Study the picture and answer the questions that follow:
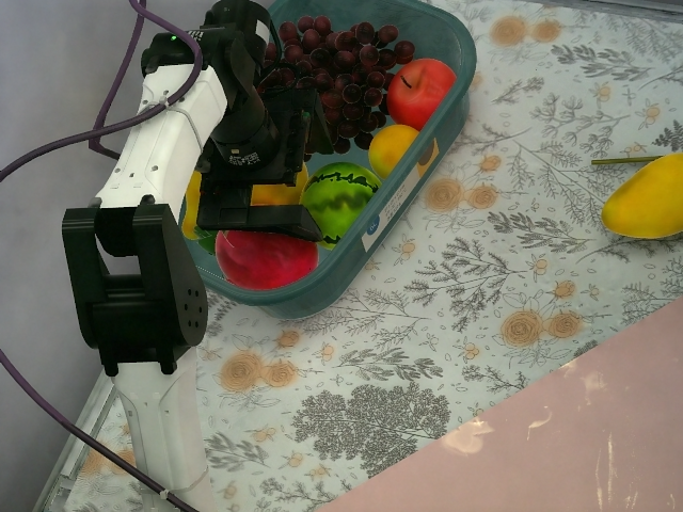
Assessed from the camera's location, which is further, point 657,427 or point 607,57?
point 607,57

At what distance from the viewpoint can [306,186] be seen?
2.272 meters

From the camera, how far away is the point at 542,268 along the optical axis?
2.230m

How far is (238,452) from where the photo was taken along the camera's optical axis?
87.66 inches

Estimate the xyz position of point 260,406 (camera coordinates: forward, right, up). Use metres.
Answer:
(2.246, -0.077, -0.145)

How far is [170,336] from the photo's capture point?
189.9 centimetres

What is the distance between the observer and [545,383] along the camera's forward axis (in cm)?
215.9

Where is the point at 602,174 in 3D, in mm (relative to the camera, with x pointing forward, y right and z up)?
(2266, 252, 79)

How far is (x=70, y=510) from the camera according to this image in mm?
2251

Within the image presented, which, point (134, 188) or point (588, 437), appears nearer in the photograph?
point (134, 188)

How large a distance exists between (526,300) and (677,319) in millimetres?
149

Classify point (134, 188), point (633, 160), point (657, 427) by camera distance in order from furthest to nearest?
point (633, 160)
point (657, 427)
point (134, 188)

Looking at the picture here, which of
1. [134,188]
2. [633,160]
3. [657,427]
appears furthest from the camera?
[633,160]

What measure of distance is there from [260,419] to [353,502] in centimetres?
14.0

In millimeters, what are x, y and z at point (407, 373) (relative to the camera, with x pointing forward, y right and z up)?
(2214, 62, -111)

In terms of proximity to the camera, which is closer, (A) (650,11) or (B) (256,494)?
(B) (256,494)

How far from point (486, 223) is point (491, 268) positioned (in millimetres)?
53

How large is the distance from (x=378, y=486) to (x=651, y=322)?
294mm

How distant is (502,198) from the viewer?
228.8 cm

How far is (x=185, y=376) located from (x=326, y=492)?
29.1 centimetres

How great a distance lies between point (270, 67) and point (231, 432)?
0.356 m

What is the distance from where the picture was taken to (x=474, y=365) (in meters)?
2.196

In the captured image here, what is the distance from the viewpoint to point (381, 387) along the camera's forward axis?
2.215 metres
